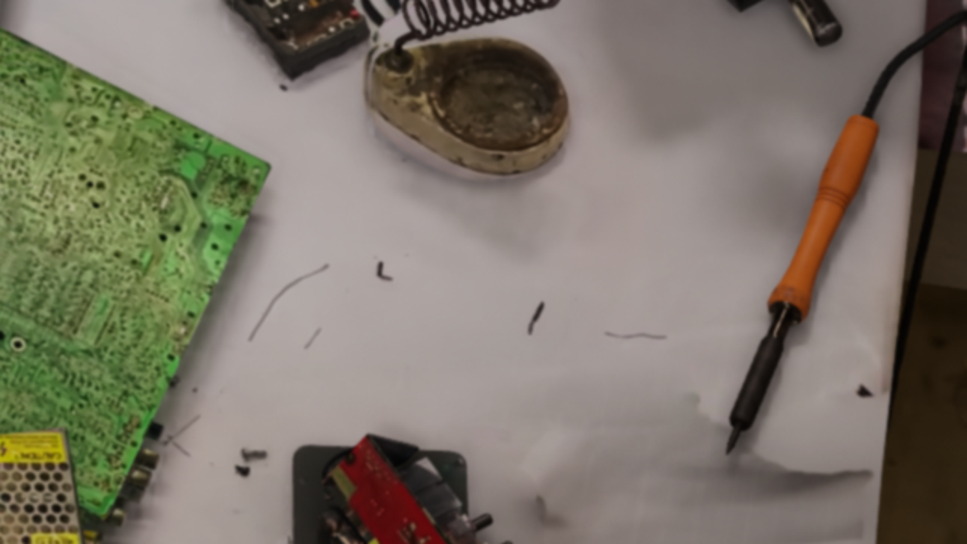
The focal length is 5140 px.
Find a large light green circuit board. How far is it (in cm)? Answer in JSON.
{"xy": [65, 293], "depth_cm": 247.4}
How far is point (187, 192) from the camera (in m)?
2.530
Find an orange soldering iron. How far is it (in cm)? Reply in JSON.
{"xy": [820, 228], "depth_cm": 255.5}
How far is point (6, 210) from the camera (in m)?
2.490
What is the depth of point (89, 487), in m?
2.416
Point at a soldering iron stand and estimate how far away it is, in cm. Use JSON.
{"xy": [509, 127], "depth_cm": 260.2}
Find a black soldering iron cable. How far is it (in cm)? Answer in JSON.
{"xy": [919, 264], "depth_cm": 282.9}
